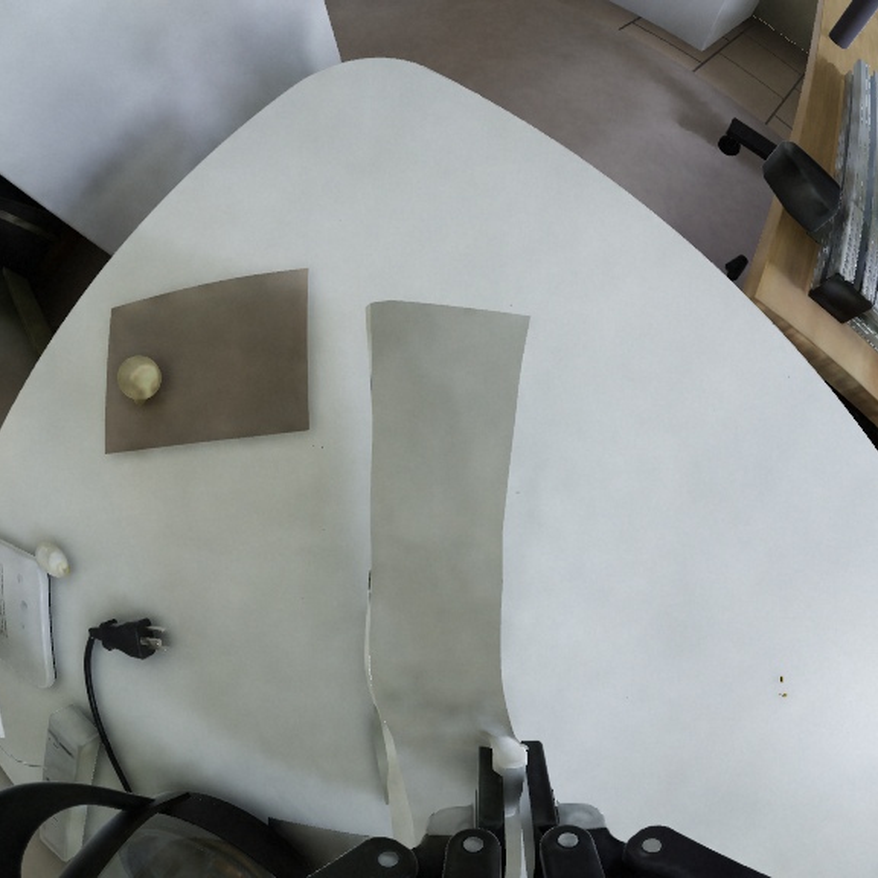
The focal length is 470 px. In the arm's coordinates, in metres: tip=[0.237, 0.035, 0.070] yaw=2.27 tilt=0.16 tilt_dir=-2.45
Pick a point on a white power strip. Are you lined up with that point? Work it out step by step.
White power strip: pixel (73, 764)
Spot straight below the gripper: (492, 644)
Error right in the picture ≈ -0.315 m
Error up in the picture ≈ -0.139 m
Picture right, in the arm's axes = (cos(yaw), sin(yaw)) = (cos(2.27), sin(2.27)) = (-0.644, 0.765)
Picture up, in the arm's axes = (-sin(yaw), cos(yaw)) = (-0.765, -0.644)
Move = error right * picture right + error up * picture up = -0.315 * (-0.644, 0.765) + (-0.139) * (-0.765, -0.644) = (0.309, -0.151) m
Target = tip + move = (0.237, 0.035) + (0.309, -0.151) = (0.546, -0.116) m
Distance to move = sqrt(0.309^2 + (-0.151)^2) = 0.344 m
Lined up (within 0.02 m)? 0.344 >= 0.02, so no
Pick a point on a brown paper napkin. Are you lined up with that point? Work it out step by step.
Brown paper napkin: pixel (238, 366)
Spot straight below the gripper: (492, 644)
Error right in the picture ≈ -0.157 m
Error up in the picture ≈ 0.160 m
Picture right, in the arm's axes = (cos(yaw), sin(yaw)) = (cos(2.27), sin(2.27)) = (-0.644, 0.765)
Picture up, in the arm's axes = (-sin(yaw), cos(yaw)) = (-0.765, -0.644)
Move = error right * picture right + error up * picture up = -0.157 * (-0.644, 0.765) + 0.160 * (-0.765, -0.644) = (-0.021, -0.223) m
Target = tip + move = (0.237, 0.035) + (-0.021, -0.223) = (0.216, -0.188) m
Distance to move = sqrt((-0.021)^2 + (-0.223)^2) = 0.224 m
Lined up (within 0.02 m)? 0.224 >= 0.02, so no
